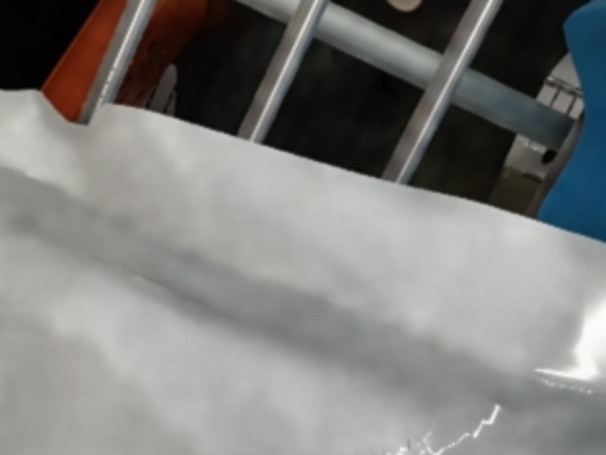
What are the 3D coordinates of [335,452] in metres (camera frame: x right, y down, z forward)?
(0.002, 0.016, 0.045)

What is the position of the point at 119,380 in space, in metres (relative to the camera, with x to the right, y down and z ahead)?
(-0.016, 0.012, 0.049)

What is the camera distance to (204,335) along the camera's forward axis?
0.050 m

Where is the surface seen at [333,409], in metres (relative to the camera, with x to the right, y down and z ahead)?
(0.002, 0.013, 0.047)

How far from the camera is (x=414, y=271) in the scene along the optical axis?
4.5 centimetres

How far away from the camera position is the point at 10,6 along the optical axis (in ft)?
0.679

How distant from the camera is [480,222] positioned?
4.5 cm

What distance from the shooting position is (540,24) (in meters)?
0.400

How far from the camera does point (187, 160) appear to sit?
0.048 meters

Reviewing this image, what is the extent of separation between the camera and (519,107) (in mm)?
84

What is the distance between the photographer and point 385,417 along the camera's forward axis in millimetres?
47

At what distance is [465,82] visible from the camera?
3.23 inches
